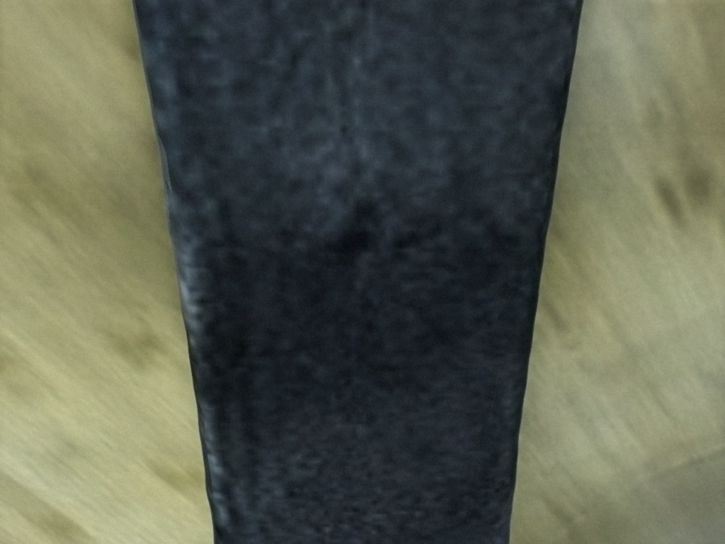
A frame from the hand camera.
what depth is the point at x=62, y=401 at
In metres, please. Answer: 0.16m
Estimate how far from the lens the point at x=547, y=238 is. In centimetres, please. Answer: 14cm
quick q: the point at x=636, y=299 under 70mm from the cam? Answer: no
